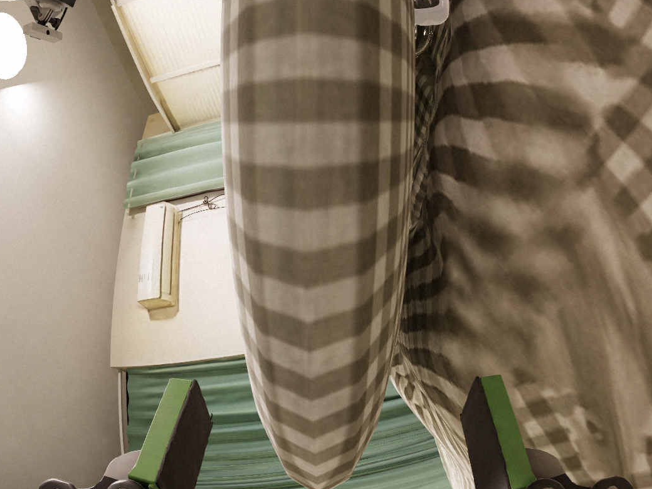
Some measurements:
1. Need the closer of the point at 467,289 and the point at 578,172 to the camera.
the point at 578,172
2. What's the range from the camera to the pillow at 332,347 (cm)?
10.5 centimetres
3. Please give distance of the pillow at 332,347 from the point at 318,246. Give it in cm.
3.4 centimetres
